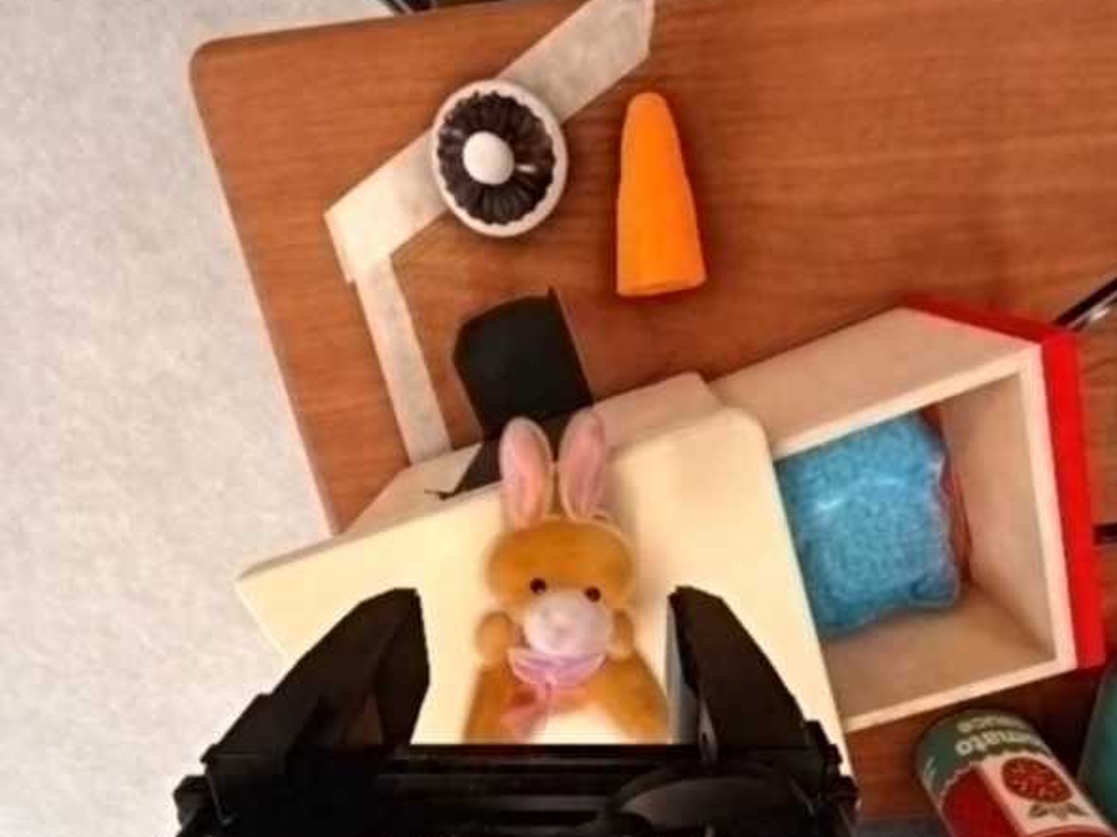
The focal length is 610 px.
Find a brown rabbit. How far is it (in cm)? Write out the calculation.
Pixel: (546, 603)
Edge pixels: (563, 436), (563, 719)
Size in the image = 719 - 436 = 283 px
Real size: about 6.6 cm
Distance = focal length * real size / size in the image = 610 * 6.6 / 283 = 14.2 cm
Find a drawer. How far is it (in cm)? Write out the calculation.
Pixel: (898, 358)
Edge pixels: (937, 301), (1039, 677)
Size in the image = sqrt((1039 - 937)^2 + (677 - 301)^2) = 390 px
Real size: about 12.9 cm
Distance = focal length * real size / size in the image = 610 * 12.9 / 390 = 20.2 cm
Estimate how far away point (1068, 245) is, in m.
0.225
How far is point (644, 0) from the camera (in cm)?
19.8
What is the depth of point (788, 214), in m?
0.223
